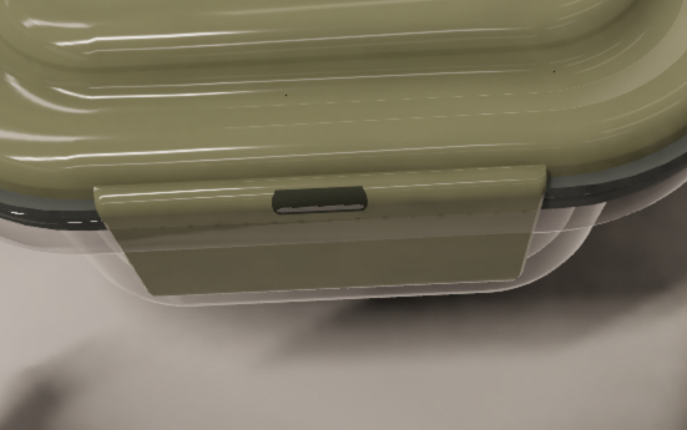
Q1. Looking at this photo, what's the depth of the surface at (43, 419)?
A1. 139 millimetres.

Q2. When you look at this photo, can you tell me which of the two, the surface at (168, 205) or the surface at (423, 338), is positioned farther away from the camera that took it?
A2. The surface at (423, 338).

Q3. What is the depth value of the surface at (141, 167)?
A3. 95 millimetres.

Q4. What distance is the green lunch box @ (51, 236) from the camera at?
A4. 100 millimetres.

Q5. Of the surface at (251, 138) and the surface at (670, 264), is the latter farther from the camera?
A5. Yes.

